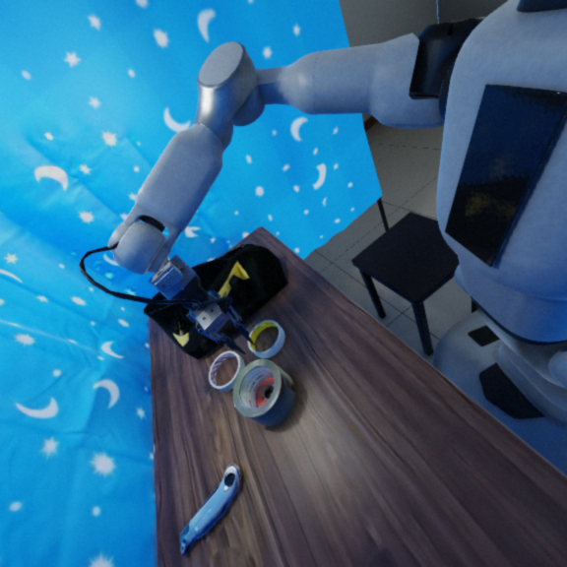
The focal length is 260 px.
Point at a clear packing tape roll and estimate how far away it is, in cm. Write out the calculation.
Pixel: (249, 409)
Endpoints: (237, 378), (293, 406)
Apparent span = √((293 − 237)² + (406 − 378)²) = 63 px
Physical span ≈ 12.9 cm
Depth = focal length × physical span ÷ apparent span = 260 × 12.9 ÷ 63 = 53.2 cm
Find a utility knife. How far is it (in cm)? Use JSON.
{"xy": [192, 533], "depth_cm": 45.5}
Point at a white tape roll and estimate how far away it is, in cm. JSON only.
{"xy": [277, 348], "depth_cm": 61.2}
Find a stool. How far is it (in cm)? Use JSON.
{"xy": [413, 238], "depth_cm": 97.6}
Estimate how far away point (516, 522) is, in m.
0.301
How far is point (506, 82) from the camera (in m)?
0.220
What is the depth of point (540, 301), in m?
0.301
